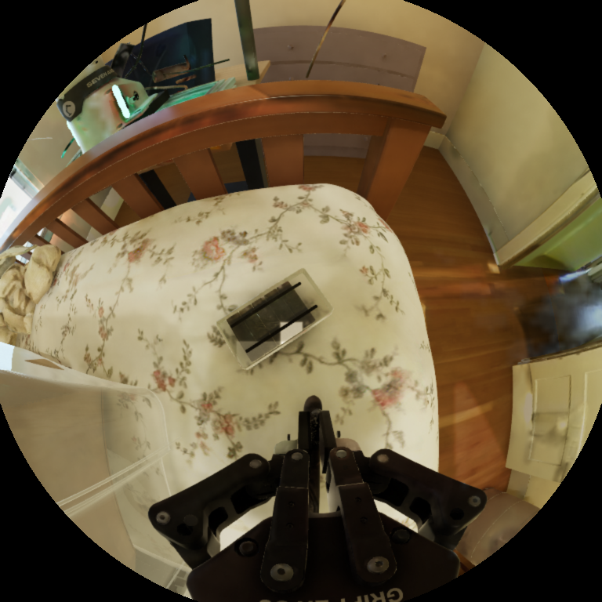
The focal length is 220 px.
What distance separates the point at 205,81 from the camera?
1.147ft

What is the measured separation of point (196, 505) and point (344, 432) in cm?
14.8

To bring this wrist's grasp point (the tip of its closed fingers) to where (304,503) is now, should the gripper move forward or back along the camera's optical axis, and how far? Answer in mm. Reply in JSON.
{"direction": "back", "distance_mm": 75}

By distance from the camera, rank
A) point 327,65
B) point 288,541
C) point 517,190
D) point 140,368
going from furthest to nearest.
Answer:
point 517,190 → point 327,65 → point 140,368 → point 288,541

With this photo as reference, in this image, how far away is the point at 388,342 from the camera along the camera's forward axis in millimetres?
194

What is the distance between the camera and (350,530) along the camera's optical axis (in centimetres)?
3.9

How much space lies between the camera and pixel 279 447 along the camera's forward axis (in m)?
0.09

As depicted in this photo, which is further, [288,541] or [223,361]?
[223,361]

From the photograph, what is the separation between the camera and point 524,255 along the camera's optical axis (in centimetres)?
88.3

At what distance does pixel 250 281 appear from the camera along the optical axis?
20.3cm

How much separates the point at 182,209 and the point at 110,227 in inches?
7.61

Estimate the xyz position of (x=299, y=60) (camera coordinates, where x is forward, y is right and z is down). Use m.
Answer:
(0.672, -0.011, -1.311)

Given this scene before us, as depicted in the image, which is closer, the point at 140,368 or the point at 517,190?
the point at 140,368

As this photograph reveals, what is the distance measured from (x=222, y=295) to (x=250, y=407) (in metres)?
0.11

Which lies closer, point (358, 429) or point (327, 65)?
point (358, 429)

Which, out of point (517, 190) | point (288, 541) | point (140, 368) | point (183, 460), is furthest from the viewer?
point (517, 190)

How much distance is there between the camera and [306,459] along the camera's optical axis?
0.08 m

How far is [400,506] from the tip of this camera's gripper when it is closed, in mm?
77

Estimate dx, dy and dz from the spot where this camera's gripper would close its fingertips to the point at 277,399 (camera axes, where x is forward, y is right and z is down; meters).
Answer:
(0.052, -0.029, 0.007)

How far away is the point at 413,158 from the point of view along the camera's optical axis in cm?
22.1

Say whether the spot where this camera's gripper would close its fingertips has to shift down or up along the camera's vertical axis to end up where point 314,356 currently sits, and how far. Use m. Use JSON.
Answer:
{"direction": "up", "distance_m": 0.030}

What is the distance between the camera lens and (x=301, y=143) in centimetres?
21.6

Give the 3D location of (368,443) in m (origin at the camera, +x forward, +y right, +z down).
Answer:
(0.161, 0.060, 0.127)

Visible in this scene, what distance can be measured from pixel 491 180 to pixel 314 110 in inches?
69.53

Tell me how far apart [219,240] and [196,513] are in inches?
9.27

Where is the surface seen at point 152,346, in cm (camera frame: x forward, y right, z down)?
(19.4, -15.9, 4.8)

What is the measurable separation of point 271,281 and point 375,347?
0.378 ft
